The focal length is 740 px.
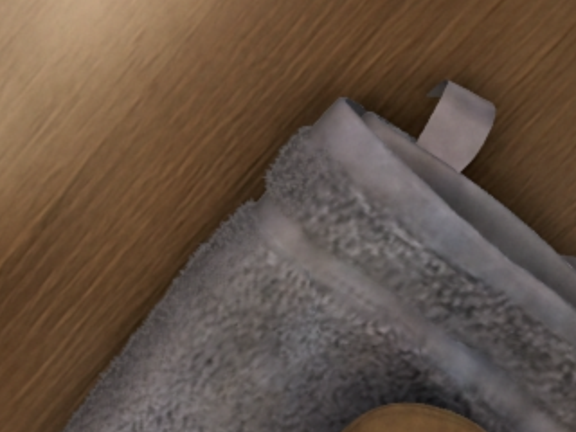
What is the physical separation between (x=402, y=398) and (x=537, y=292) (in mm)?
48

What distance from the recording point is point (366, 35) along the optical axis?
19.5 centimetres

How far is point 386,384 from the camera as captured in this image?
0.204 metres

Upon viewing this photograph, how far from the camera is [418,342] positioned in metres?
0.199

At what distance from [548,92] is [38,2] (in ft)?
0.455

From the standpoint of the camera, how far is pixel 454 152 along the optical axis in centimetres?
18.1

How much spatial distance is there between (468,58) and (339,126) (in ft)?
0.140

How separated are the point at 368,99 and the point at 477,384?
0.084 meters

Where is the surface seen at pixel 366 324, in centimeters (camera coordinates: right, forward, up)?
(2.1, 19.7, -2.9)

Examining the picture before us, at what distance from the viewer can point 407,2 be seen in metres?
0.192

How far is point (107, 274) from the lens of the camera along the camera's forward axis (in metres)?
0.218

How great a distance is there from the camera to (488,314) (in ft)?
0.640

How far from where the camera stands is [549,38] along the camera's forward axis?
19.2 centimetres

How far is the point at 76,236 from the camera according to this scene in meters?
0.216

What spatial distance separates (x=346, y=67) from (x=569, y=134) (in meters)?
0.064

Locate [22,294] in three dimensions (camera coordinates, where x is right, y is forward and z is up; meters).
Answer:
(-0.078, 0.222, -0.023)

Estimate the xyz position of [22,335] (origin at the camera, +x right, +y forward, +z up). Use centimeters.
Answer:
(-7.9, 22.6, -3.6)
